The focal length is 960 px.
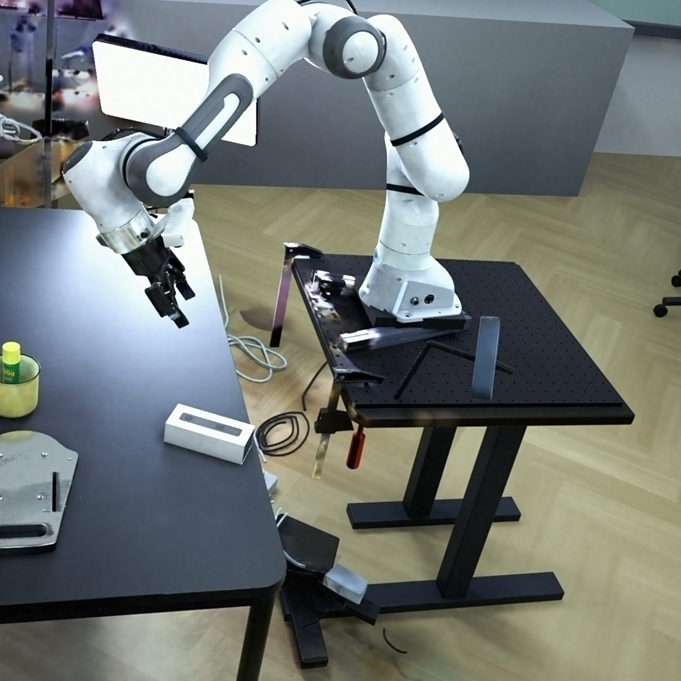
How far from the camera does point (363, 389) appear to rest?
6.102 ft

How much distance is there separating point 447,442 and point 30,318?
1174 millimetres

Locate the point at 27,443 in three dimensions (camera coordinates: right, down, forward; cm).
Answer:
(-55.0, 18.2, 168.9)

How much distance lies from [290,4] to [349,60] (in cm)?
13.3

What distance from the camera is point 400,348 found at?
6.592ft

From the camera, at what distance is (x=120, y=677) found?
2.203 meters

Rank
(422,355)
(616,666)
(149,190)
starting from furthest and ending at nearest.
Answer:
(616,666) > (422,355) > (149,190)

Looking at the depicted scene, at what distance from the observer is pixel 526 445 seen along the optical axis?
10.589 ft

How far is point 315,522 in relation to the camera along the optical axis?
8.987 ft

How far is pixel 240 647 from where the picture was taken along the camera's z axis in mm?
2332

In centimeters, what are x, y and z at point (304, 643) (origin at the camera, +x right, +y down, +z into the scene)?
(-8.9, 73.7, 233.3)

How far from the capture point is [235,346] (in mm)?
3407

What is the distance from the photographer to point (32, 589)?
4.766 ft

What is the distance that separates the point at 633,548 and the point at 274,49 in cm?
198.1

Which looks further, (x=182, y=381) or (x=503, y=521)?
(x=503, y=521)

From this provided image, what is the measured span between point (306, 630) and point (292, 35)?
1.447 metres

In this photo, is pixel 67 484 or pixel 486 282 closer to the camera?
pixel 67 484

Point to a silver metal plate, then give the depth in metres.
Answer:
(26,456), 1.663 metres
